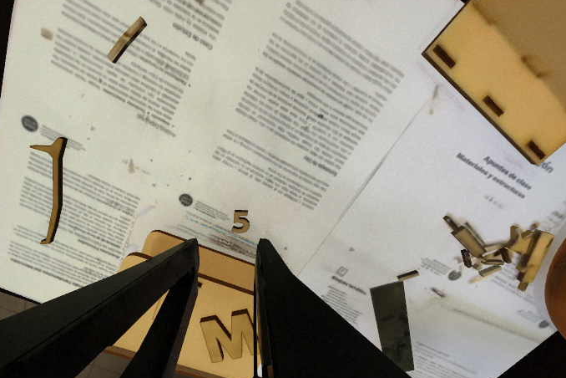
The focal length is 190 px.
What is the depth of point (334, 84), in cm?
10.2
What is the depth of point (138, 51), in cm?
9.8
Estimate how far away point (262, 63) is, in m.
0.099
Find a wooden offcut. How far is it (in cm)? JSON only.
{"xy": [542, 247], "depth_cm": 12.3}
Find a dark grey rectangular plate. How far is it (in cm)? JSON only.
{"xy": [387, 327], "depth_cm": 14.7}
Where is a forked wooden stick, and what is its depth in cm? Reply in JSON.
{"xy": [58, 146], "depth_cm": 10.8}
